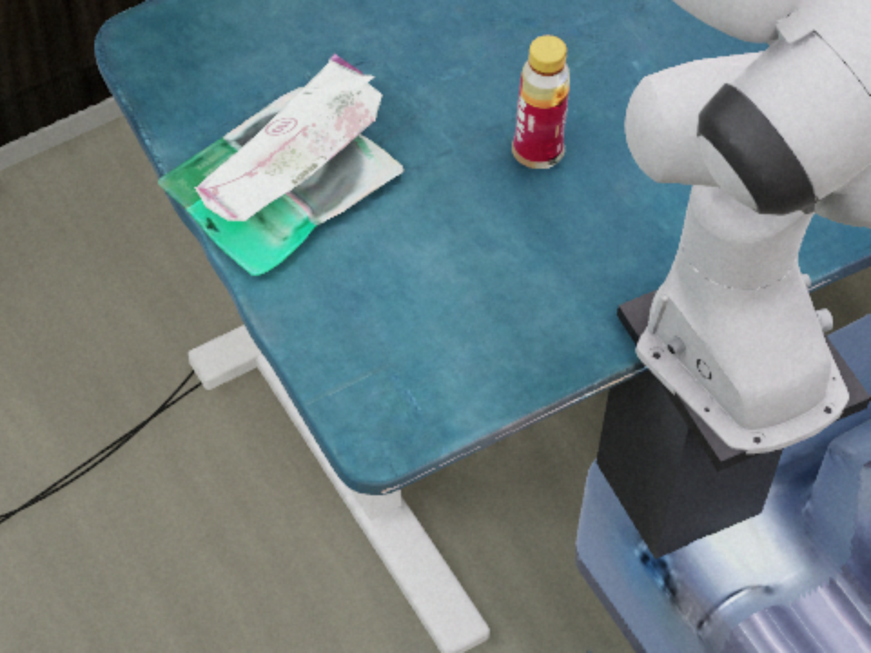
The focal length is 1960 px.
Prompt: What's the grasp width for the red bottle at (541, 126) in cm?
Response: Just about 5 cm.

Prompt: the depth at the red bottle at (541, 126) in cm?
Response: Depth: 207 cm.

